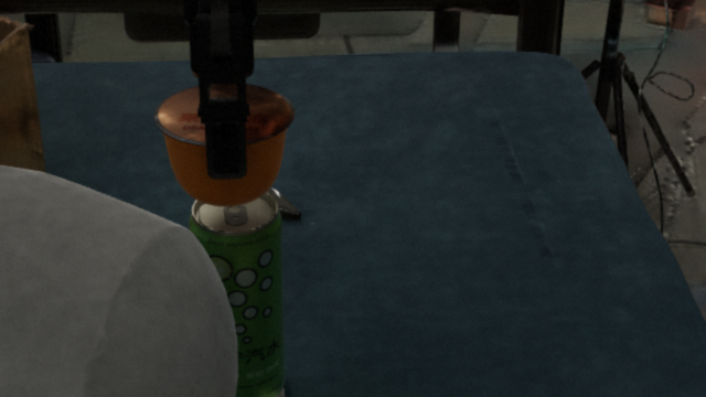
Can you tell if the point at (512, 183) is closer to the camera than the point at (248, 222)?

no

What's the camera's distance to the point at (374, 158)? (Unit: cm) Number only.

114.1

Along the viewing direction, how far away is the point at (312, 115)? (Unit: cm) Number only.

120.7

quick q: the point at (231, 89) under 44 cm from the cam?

no

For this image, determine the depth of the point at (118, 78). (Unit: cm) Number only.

126.4

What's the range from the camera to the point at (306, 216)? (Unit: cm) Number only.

105.6

